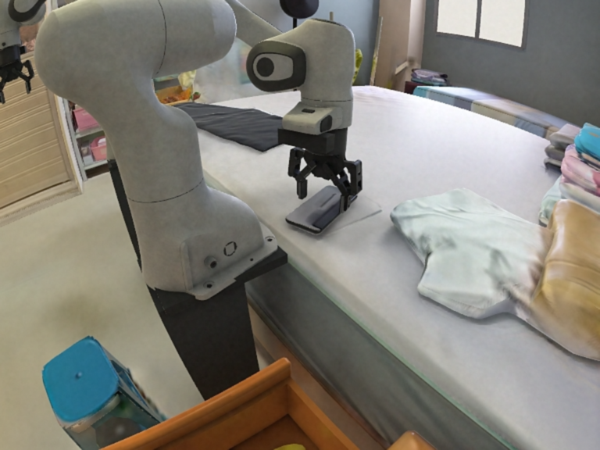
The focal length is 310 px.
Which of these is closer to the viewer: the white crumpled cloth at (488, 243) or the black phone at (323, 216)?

The white crumpled cloth

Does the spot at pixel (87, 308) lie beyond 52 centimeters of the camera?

Yes

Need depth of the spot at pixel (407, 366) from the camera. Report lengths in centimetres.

Approx. 33.8 centimeters

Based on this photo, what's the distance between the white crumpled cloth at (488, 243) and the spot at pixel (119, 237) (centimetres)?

Approx. 154.3 centimeters

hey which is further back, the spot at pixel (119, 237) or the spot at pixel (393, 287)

The spot at pixel (119, 237)

